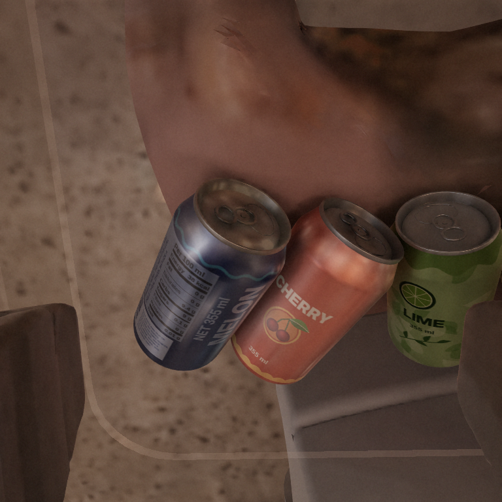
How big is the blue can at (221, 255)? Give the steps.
True size ≈ 12.5 cm
Opposite edges: (176, 370), (250, 184)
Apparent size = √((250 - 176)² + (370 - 184)²) = 200 px
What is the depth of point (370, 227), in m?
0.22
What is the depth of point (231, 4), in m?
0.18
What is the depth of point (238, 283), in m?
0.18
